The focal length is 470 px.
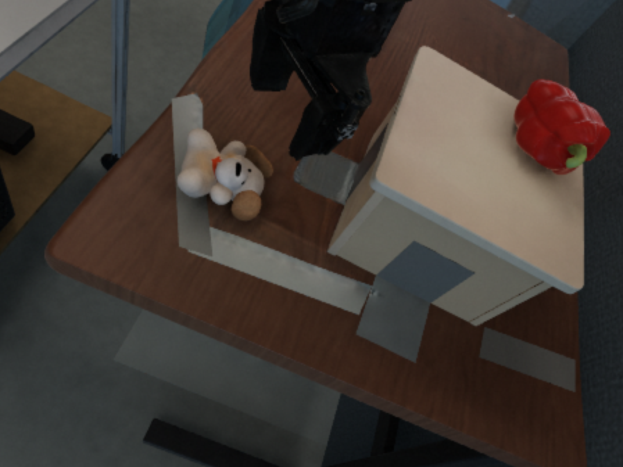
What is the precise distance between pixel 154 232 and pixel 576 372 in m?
0.350

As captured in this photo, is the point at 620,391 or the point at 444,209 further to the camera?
the point at 620,391

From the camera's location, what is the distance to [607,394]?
357 mm

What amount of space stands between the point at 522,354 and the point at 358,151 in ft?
0.715

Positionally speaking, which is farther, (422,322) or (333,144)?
(422,322)

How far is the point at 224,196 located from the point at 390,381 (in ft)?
0.556

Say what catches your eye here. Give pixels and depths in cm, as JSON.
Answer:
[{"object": "drawer box", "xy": [436, 153], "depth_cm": 29.4}, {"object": "puppy doll", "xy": [226, 176], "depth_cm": 31.4}, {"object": "red pepper", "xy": [555, 129], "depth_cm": 29.7}]

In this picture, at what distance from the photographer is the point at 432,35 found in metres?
0.556

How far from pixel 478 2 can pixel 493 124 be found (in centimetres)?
40.9

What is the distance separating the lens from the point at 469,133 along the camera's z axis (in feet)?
1.036

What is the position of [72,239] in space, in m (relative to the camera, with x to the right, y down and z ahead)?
(-0.145, 0.003, 0.296)

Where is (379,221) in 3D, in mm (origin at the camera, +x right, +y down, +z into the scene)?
(45, -8, 308)

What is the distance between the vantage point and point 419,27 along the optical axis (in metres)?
0.555

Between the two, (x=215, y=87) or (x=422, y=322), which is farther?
(x=215, y=87)

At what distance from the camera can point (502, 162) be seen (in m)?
0.313

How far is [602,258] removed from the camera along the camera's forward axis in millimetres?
424

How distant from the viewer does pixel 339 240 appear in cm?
33.6

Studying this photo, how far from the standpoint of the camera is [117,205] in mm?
316
